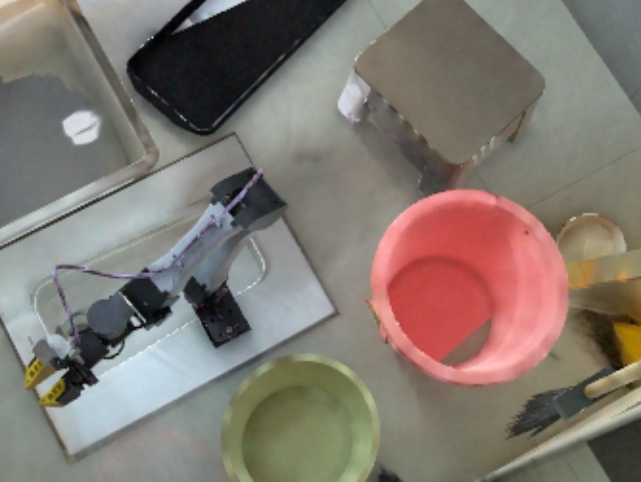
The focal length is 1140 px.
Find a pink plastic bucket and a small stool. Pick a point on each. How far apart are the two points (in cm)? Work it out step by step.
Pink plastic bucket: at (432, 248), depth ≈ 224.9 cm
Small stool: at (448, 66), depth ≈ 220.3 cm
Difference across the image ≈ 35.6 cm
Depth difference = 224.9 - 220.3 = 4.6 cm
Total distance = √(difference across the image² + depth difference²) = √(35.6² + 4.6²) = 35.9 cm
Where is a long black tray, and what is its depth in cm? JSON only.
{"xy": [238, 45], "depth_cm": 242.2}
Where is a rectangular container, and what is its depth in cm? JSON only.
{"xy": [23, 96], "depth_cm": 224.9}
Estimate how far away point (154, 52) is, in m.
2.408
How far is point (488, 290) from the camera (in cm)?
228.1
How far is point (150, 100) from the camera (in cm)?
234.9
